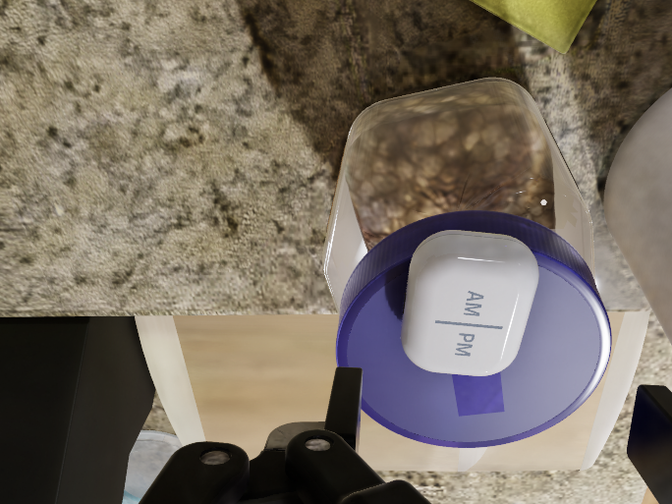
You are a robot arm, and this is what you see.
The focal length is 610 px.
the knife block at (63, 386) along-axis offset from the gripper tips: 11 inches
the surface at (232, 18) forward separation from the fingertips along the tool axis: 8 inches
the pill box at (469, 311) separation from fingertips: 2 inches
hand move to the surface at (565, 99): right: 3 inches, up: 3 inches, forward: 9 inches
tool-frame move to the surface at (42, 140): left: 10 inches, up: 2 inches, forward: 9 inches
